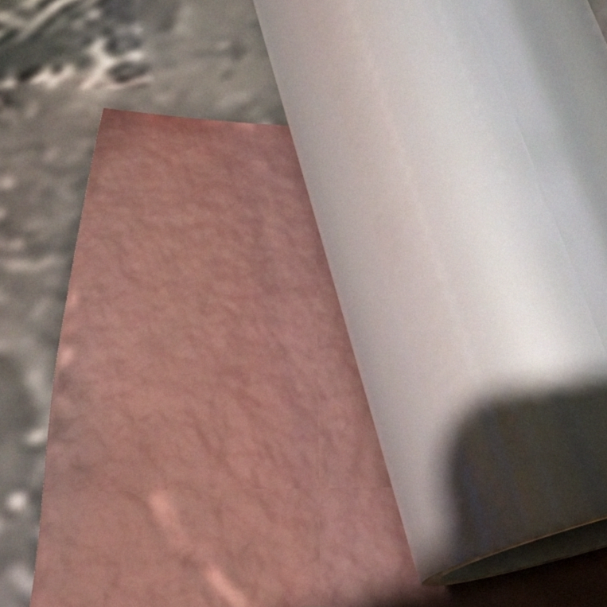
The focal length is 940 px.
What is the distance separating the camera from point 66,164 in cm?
12.4

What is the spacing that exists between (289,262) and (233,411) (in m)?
0.02

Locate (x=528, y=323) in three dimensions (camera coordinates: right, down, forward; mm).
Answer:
(18, 2, 74)

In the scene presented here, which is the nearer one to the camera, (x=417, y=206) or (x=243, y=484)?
(x=417, y=206)

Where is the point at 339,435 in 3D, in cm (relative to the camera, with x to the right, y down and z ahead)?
(0.4, 1.5, 10.6)

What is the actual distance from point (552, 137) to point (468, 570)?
43mm

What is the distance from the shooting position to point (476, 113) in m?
0.08

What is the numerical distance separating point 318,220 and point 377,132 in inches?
0.53

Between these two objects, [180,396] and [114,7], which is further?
[114,7]

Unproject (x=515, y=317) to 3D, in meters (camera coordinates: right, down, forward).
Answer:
(0.017, 0.001, 0.075)

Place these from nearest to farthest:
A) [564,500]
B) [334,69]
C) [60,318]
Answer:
[564,500] < [334,69] < [60,318]

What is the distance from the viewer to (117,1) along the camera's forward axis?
134 mm

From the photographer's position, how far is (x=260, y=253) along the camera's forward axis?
0.12 meters

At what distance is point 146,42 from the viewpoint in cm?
13.1

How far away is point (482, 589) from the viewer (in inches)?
3.91

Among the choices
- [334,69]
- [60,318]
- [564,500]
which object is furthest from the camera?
[60,318]

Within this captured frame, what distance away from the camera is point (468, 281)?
77mm

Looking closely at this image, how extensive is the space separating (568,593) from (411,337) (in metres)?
0.04

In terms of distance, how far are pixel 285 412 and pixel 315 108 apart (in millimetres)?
35

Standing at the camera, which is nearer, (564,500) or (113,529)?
(564,500)

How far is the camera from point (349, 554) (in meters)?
0.10

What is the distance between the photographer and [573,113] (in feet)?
0.27

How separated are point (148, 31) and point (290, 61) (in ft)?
0.14
